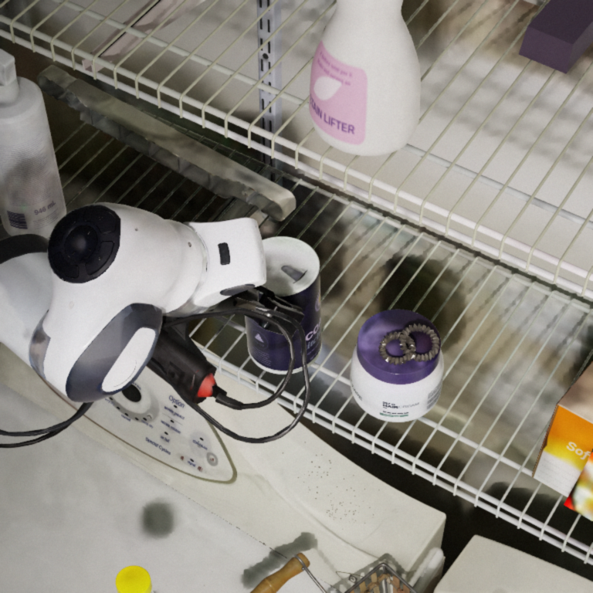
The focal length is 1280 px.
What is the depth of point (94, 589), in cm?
161.0
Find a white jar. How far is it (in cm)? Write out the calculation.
Pixel: (415, 401)
Edges: (349, 380), (441, 388)
Size in the image = sqrt((441 - 349)^2 + (388 - 380)^2) = 92 px
Actual size ≈ 10.0 cm
Distance from the camera = focal length * actual size / size in the image = 1280 * 10.0 / 92 = 139.1 cm
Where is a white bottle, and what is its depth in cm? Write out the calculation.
Pixel: (381, 119)
Edges: (310, 77), (420, 77)
Size in the image = 420 - 310 = 110 px
Actual size ≈ 9.4 cm
Distance from the camera = focal length * actual size / size in the image = 1280 * 9.4 / 110 = 109.4 cm
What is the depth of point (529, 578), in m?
1.479
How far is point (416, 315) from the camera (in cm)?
138.3
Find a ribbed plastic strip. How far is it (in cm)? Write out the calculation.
Pixel: (207, 159)
Edges: (156, 160), (173, 128)
Size in the image = sqrt((173 - 156)^2 + (160 - 128)^2) = 36 px
Actual size ≈ 4.8 cm
Distance from the camera = focal length * actual size / size in the image = 1280 * 4.8 / 36 = 170.7 cm
